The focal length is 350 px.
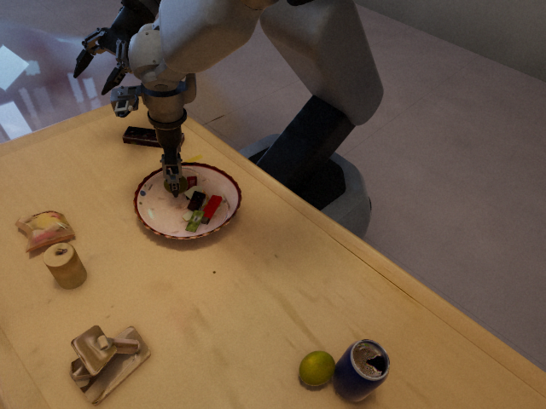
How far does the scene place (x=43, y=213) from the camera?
718mm

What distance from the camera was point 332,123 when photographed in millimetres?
1022

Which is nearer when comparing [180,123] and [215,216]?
[180,123]

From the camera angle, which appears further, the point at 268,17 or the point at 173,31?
the point at 268,17

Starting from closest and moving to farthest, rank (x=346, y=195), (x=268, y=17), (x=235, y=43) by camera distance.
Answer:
1. (x=235, y=43)
2. (x=268, y=17)
3. (x=346, y=195)

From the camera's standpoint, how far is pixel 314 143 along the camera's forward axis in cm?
102.4

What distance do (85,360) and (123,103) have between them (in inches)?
16.03

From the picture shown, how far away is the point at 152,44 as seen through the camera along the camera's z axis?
546 millimetres

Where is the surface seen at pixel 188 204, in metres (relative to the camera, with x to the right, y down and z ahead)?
(-0.194, -0.001, 0.811)

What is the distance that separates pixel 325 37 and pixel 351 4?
0.263ft

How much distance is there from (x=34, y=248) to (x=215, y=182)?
0.39 m

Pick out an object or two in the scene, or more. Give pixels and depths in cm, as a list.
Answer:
- long dark block [134, 138]: 93.5 cm
- blue drink can [374, 370]: 52.0 cm
- small candle [62, 270]: 61.4 cm
- small dark box [198, 198]: 78.8 cm
- metallic stand [100, 366]: 50.1 cm
- lime [322, 365]: 57.0 cm

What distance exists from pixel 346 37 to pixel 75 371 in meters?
0.80

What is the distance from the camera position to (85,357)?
1.653 ft

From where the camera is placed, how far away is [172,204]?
80.7 centimetres

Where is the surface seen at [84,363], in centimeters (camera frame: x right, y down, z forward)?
(-26.4, 22.3, 49.7)

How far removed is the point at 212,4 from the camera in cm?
40.8

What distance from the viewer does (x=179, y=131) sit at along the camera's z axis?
0.69 metres
